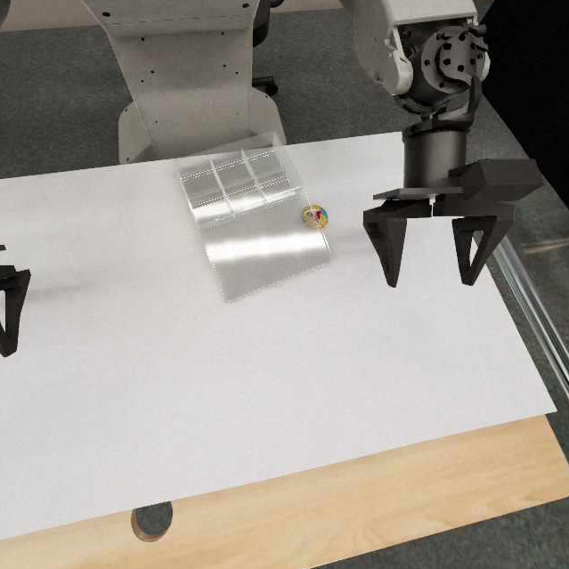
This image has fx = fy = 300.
In camera coordinates, the clear divided box seen at (256, 237) has a depth of 454 millimeters.
Of the surface at (390, 431) and the surface at (63, 54), the camera is closer to the surface at (390, 431).
Measured in 3D, the distance from the clear divided box seen at (256, 237) to the surface at (410, 367) is 284 millimeters.
Taking depth into account, the surface at (225, 463) and the surface at (184, 266) are 264 millimeters apart.
The surface at (225, 463) lies at roughly 397 millimeters from the camera.
Measured point to point, the surface at (27, 473) and the surface at (390, 431) are 447 millimeters apart.
The surface at (60, 324) lies at a distance from the surface at (63, 54) of about 1680 millimeters.
